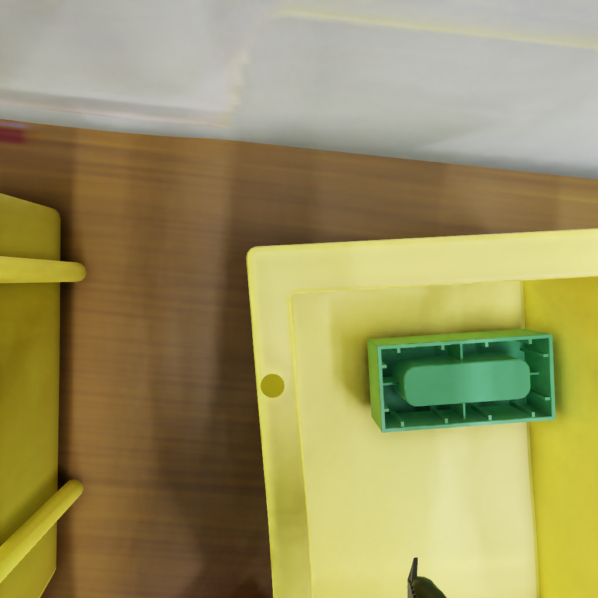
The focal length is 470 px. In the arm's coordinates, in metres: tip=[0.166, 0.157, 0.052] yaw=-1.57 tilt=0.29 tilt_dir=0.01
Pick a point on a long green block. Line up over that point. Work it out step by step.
Long green block: pixel (427, 384)
Going straight down, the gripper lands at: (298, 550)
Gap right in the image ≈ 0.050 m
Gap up in the image ≈ 0.025 m
Image right, in the arm's axes = (cos(yaw), sin(yaw)) = (cos(-1.57), sin(-1.57)) = (0.001, -1.000)
Image up, in the arm's axes = (-sin(yaw), cos(yaw)) = (1.000, 0.001)
Move = gap right · image right + gap up · image up = 0.050 · (0.001, -1.000) + 0.025 · (1.000, 0.001) = (0.025, -0.050) m
Target = tip + move = (0.166, 0.157) + (0.025, -0.050) = (0.191, 0.107) m
Distance to move = √(0.025² + (-0.050)²) = 0.056 m
Lined up before the move (within 0.02 m)? 0.056 ≥ 0.02, so no
